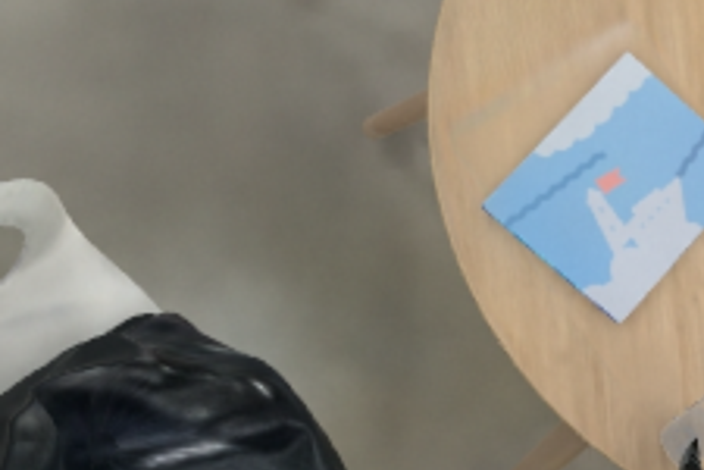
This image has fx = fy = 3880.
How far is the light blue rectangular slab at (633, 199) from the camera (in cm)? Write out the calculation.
Physical span ≈ 20.6 cm
Edge pixels: (554, 129), (688, 249)
Span in pixels = √((688 − 554)² + (249 − 129)²) = 180 px
Distance = focal length × physical span ÷ span in pixels = 3880 × 20.6 ÷ 180 = 444.0 cm
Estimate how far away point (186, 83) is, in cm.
512.9
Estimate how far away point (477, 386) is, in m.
5.142
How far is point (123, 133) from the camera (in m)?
5.077
